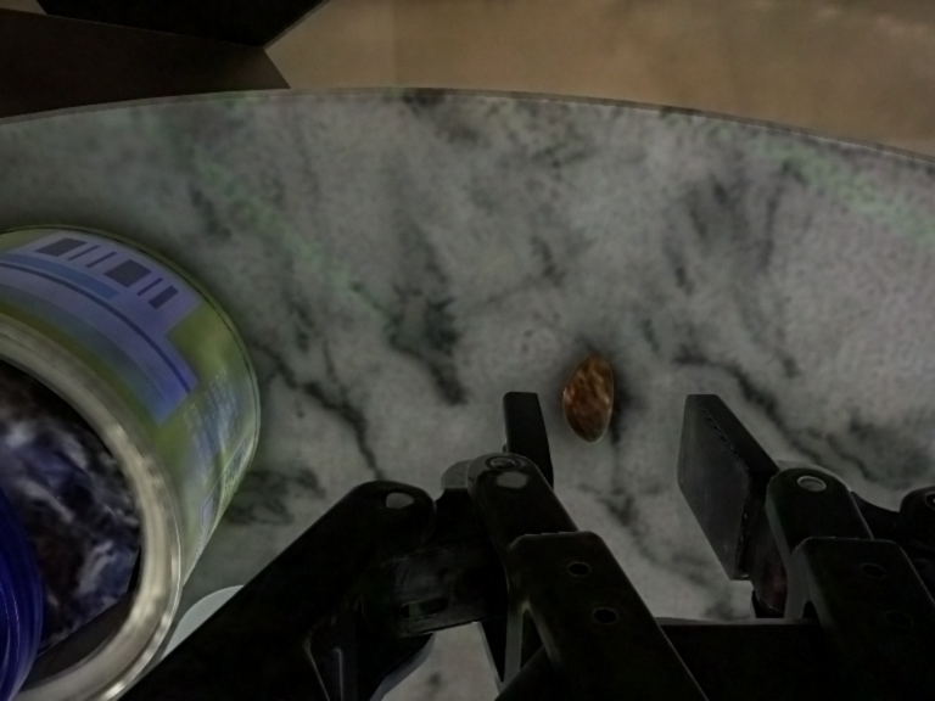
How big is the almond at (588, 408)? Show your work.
Physical size ≈ 2.0 cm
Endpoints: (588, 356), (588, 441)
Apparent size = 441 - 356 = 85 px
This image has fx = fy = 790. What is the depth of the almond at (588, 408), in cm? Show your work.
Depth = focal length × physical size / apparent size = 790 × 2.0 / 85 = 18.6 cm
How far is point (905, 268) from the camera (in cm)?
17.9
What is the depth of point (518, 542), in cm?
10.1
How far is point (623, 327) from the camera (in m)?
0.18
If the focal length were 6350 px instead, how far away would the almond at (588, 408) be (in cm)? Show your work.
Depth = focal length × physical size / apparent size = 6350 × 2.0 / 85 = 149.4 cm
